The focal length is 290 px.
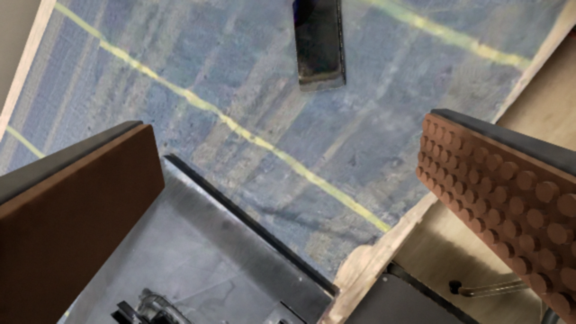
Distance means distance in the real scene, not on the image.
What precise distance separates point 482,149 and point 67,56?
2.697 feet

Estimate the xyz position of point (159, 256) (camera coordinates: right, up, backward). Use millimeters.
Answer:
(-252, -187, -573)

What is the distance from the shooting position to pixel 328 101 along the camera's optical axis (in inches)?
20.08

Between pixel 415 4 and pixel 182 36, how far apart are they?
0.42 metres

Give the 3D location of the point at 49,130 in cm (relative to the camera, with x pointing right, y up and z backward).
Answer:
(-55.7, 7.2, -67.8)

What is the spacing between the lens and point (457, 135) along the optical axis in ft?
0.22

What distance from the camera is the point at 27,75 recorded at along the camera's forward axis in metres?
0.68

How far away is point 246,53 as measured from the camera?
0.54 meters

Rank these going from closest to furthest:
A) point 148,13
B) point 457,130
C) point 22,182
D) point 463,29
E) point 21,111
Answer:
point 22,182, point 457,130, point 463,29, point 148,13, point 21,111

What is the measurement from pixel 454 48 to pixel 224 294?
0.58 metres

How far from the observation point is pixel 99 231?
0.187 feet

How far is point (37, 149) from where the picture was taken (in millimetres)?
692

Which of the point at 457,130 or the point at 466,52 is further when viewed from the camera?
the point at 466,52

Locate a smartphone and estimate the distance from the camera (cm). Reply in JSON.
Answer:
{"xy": [316, 50], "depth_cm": 49.7}

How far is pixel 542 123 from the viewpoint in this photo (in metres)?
1.12

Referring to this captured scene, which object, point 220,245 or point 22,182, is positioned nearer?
point 22,182

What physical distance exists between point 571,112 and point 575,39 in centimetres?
26.2

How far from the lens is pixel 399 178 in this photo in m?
0.49
